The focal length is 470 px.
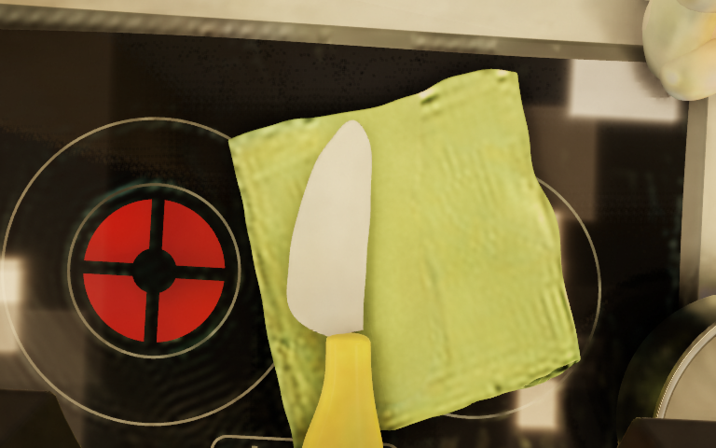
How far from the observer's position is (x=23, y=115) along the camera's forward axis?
166 millimetres

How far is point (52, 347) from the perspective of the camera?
16.6cm

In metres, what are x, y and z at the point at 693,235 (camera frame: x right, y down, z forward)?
(0.120, 0.004, 0.169)

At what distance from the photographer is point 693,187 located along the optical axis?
0.555ft

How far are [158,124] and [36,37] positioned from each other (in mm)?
52

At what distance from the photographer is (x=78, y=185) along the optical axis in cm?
16.7

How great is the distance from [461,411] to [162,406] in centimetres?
10.6

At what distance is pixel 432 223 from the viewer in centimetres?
16.0

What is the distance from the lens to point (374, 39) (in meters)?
0.168

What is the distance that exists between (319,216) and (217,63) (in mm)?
67

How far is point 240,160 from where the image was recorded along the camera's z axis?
15.9 cm

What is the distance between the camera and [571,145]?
0.169 metres

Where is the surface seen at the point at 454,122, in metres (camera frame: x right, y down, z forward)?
(0.033, -0.034, 0.160)

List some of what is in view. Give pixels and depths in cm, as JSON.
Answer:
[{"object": "yellow-handled knife", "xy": [330, 223], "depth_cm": 15.6}]
